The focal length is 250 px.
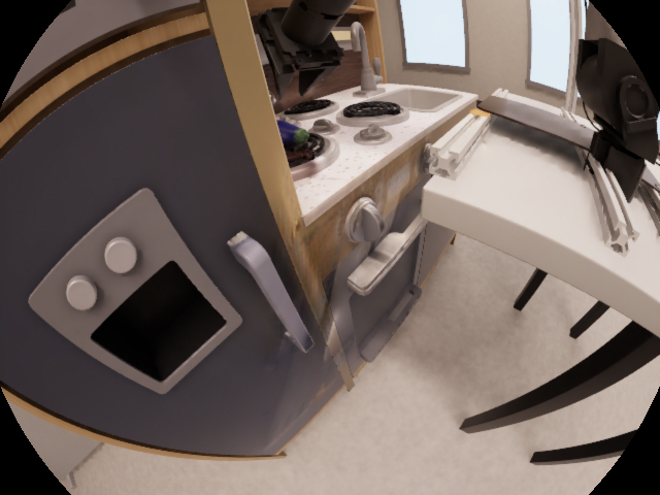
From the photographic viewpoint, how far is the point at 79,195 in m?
0.076

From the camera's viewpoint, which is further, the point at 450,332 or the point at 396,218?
the point at 450,332

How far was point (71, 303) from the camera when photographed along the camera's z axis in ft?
0.259

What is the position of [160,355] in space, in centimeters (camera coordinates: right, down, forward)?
(-15.3, 9.7, 17.1)

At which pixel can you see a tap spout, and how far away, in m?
(361,46), 0.469 m

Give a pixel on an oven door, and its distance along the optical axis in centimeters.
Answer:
[366,314], 47.2 centimeters

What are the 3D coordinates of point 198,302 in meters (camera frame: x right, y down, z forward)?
(-0.126, 0.053, 0.209)

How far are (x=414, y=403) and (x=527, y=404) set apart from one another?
389mm

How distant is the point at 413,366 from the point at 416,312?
0.187 metres

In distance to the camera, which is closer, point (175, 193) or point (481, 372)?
point (175, 193)

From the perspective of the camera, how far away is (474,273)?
0.823 meters

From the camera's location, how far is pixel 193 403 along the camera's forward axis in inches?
7.37

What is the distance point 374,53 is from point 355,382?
103.5 cm

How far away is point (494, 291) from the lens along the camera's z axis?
75.1 centimetres

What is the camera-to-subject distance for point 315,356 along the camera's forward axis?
0.345 meters

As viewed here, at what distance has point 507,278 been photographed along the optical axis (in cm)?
77.1

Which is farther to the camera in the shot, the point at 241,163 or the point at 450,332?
the point at 450,332

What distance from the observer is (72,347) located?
0.086m

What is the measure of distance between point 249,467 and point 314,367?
489mm

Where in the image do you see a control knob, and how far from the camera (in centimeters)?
[370,224], 26.9 centimeters
